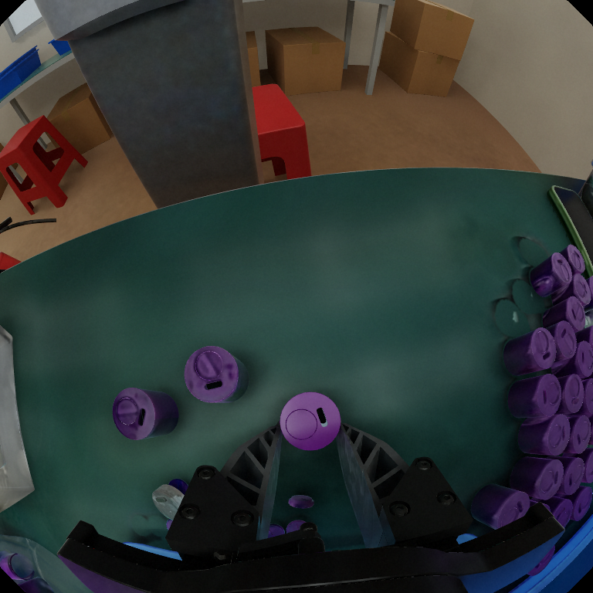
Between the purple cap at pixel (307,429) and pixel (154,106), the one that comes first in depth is the purple cap at pixel (307,429).
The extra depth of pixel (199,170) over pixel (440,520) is 17.9 cm.
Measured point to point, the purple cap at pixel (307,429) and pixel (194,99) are 22.4 cm apart.
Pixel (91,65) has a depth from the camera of 10.4 cm.
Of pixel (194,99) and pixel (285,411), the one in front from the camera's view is pixel (285,411).
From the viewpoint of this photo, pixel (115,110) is 14.7 cm away.
